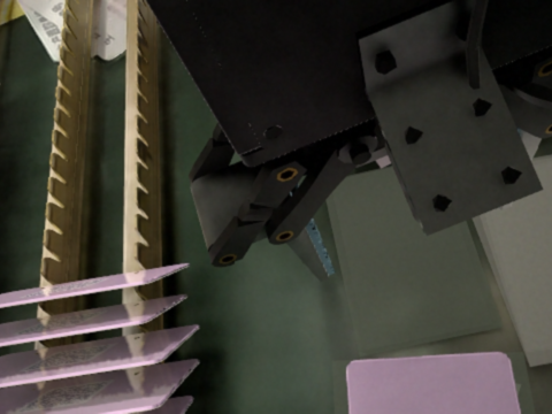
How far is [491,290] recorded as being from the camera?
24.6 centimetres

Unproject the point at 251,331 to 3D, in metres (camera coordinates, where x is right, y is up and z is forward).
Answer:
(-0.011, -0.058, 0.260)

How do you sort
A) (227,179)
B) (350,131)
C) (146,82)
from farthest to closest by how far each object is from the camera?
(146,82)
(227,179)
(350,131)

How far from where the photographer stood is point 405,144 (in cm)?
12.1

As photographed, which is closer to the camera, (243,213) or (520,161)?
(520,161)

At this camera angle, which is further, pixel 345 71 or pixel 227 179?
pixel 227 179

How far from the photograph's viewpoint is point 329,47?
0.110 metres

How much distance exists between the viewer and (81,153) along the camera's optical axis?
300mm

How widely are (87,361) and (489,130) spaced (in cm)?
15.1

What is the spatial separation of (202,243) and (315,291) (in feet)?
0.212

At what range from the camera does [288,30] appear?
4.06 inches

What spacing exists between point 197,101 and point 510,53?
0.226 m

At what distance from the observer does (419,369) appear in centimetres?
18.3

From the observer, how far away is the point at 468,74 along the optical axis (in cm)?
11.8

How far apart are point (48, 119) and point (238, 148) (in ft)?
0.842

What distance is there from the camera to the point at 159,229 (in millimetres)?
269

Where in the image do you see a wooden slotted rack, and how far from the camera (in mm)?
(74,28), 324 mm

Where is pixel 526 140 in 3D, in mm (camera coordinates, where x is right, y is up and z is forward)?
(87, 23, 189)
